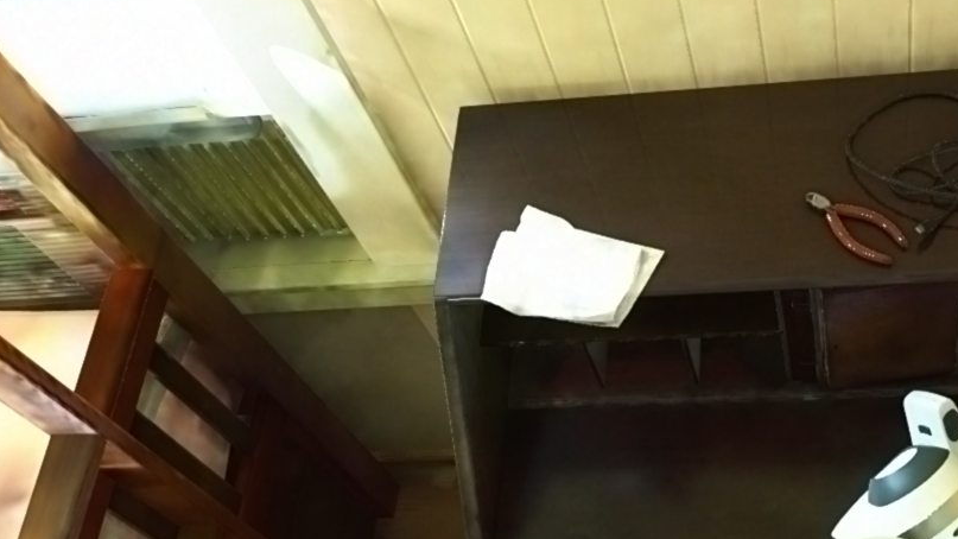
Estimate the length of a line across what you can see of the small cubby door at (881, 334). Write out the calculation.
Real span ≈ 15.1 cm
Edges: (825, 339), (957, 328)
Span in the image = sqrt((957 - 825)^2 + (339 - 328)^2) = 132 px
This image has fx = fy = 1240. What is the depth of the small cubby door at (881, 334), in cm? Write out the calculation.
Distance from the camera = focal length * real span / span in the image = 1240 * 15.1 / 132 = 141.8 cm
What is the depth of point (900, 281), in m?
1.288
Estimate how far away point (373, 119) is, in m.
1.532
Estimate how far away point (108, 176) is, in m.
1.556
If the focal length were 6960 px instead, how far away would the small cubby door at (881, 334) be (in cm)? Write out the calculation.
Distance from the camera = focal length * real span / span in the image = 6960 * 15.1 / 132 = 796.2 cm
